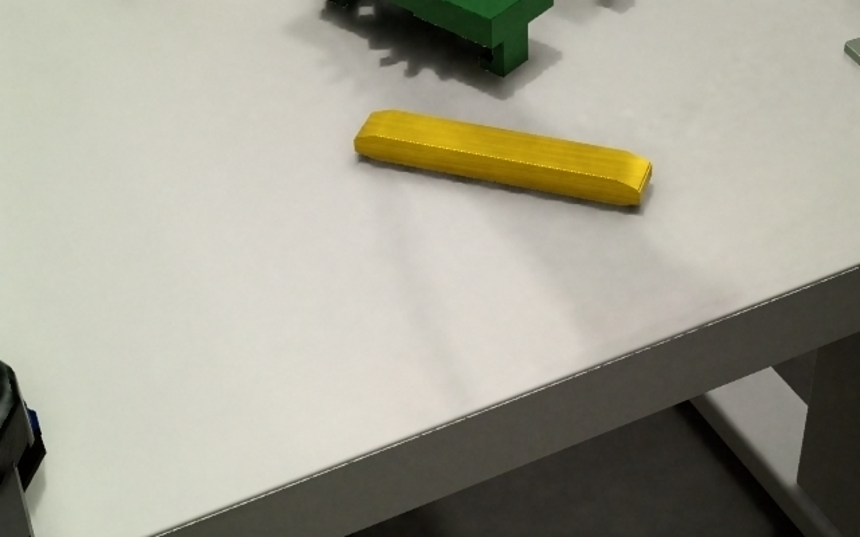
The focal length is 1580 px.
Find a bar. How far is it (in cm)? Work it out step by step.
Location: (387, 138)
Edges: (360, 130), (648, 182)
Apparent size = √((648 - 360)² + (182 - 130)²) = 293 px
Actual size ≈ 8.0 cm
Distance from the camera = focal length × actual size / apparent size = 1580 × 8.0 / 293 = 43.1 cm
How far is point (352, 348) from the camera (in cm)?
37.7
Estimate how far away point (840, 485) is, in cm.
119.0
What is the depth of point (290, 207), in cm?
41.8
